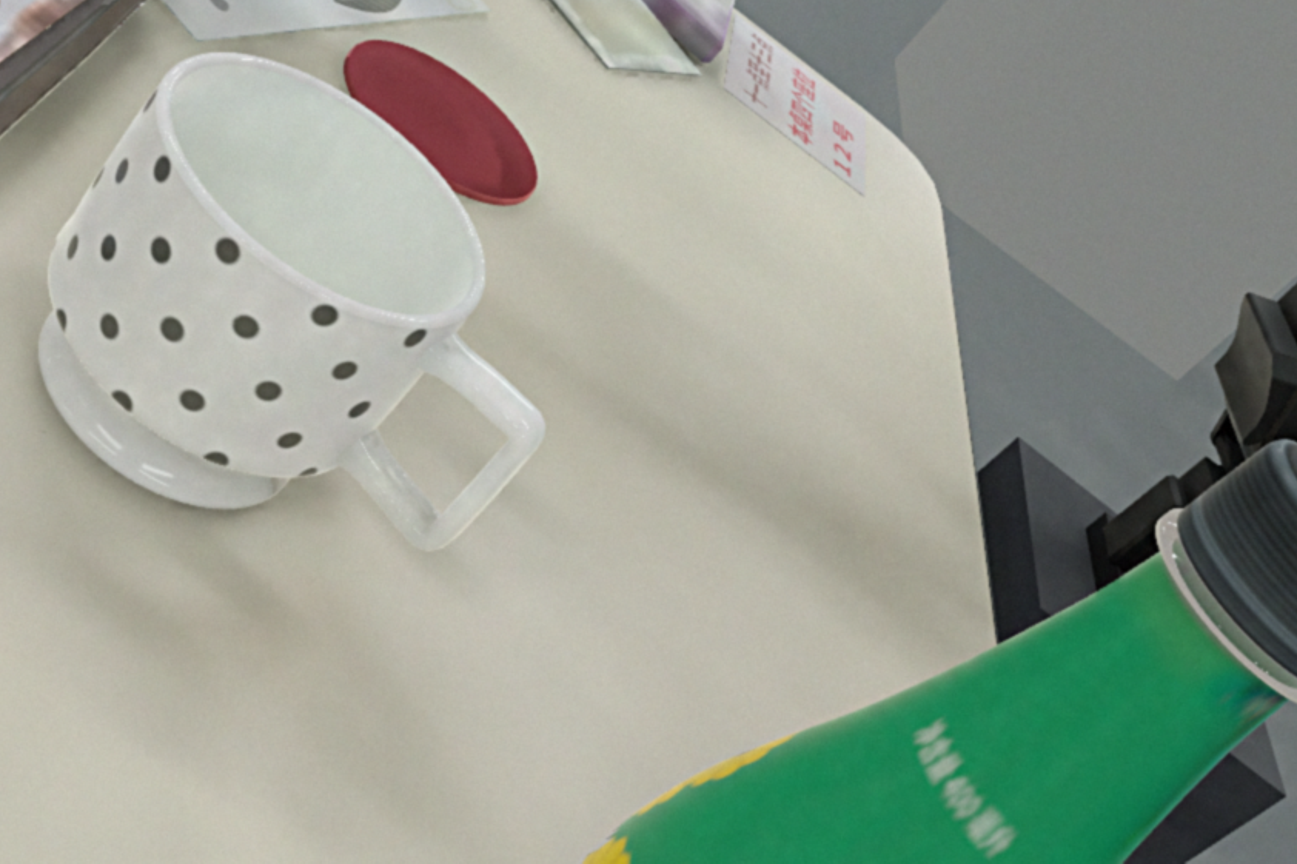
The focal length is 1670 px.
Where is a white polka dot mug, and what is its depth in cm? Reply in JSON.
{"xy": [230, 318], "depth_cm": 36.7}
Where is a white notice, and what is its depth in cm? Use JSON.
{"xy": [804, 125], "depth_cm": 93.3}
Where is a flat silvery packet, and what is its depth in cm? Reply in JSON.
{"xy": [599, 0], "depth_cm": 84.1}
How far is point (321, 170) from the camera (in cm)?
44.4
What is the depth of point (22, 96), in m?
0.46
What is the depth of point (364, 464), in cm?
40.9
